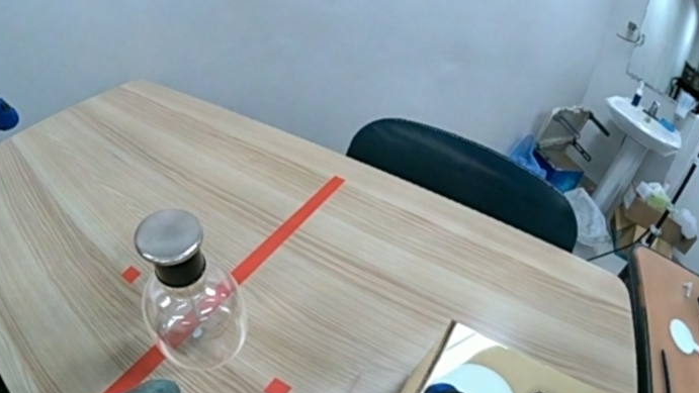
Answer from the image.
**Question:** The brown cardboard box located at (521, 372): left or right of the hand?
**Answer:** Right.

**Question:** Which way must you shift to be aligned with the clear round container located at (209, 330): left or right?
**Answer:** Left.

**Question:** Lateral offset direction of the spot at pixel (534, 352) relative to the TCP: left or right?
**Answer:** Right.

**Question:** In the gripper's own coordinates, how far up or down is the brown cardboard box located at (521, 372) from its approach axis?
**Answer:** Down: 8.9 cm.

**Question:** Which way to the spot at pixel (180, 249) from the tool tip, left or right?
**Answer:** Left.

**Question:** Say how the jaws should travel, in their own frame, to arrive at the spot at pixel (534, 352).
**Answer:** Right: 25.6 cm; down: 17.5 cm; forward: 16.7 cm.

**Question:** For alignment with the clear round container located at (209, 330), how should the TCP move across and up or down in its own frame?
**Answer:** Left: 8.1 cm; down: 7.3 cm.

